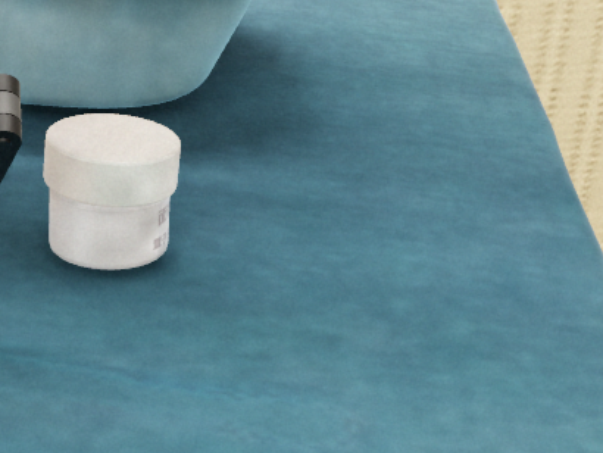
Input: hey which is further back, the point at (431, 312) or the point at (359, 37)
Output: the point at (359, 37)
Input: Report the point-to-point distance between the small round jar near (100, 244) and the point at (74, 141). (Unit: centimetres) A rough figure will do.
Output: 4cm
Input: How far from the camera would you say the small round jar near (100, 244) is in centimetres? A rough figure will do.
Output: 62cm
